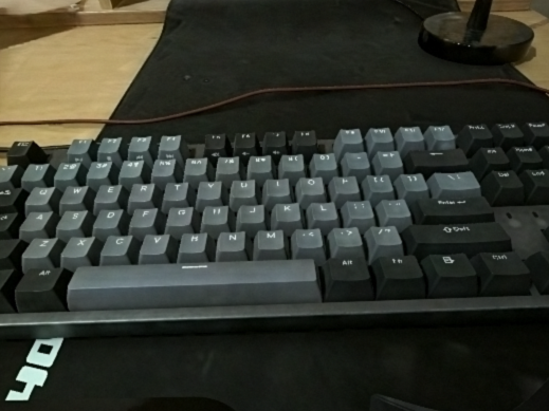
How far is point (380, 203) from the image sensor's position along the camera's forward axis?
0.708 ft

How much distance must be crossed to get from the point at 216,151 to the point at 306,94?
17.0 centimetres

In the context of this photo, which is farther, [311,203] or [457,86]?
[457,86]

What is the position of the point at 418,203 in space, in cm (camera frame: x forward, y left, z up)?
(21.3, -7.7, 0.1)

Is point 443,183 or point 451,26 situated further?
point 451,26

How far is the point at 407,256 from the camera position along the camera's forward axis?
0.189 meters

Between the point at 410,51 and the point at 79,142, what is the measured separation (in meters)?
0.378

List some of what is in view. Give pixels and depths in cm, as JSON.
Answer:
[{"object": "keyboard", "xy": [349, 237], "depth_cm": 19.7}, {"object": "black lamp", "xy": [482, 35], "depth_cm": 43.7}]

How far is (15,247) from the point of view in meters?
0.197

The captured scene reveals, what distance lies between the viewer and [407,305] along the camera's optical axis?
0.591 ft

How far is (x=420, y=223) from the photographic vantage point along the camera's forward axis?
0.207m

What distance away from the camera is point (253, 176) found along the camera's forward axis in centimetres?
23.2

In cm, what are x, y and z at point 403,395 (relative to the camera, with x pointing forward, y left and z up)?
(16.6, -5.4, -8.0)

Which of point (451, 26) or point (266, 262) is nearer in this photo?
point (266, 262)

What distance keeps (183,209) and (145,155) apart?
5.7 cm

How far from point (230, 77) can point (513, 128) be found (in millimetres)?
274

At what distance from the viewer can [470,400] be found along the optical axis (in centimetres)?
16.4

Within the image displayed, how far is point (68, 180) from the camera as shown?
0.232 metres
